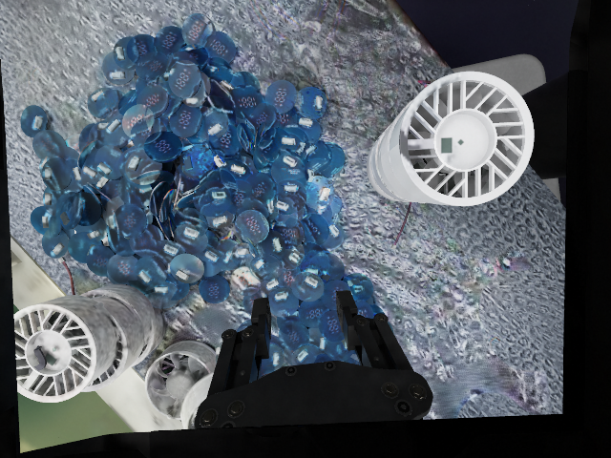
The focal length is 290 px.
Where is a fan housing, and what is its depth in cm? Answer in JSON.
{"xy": [454, 105], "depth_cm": 18.2}
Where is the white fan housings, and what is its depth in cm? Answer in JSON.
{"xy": [386, 140], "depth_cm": 20.3}
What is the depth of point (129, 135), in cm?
28.0
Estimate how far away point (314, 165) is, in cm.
29.6
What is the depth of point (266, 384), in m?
0.12
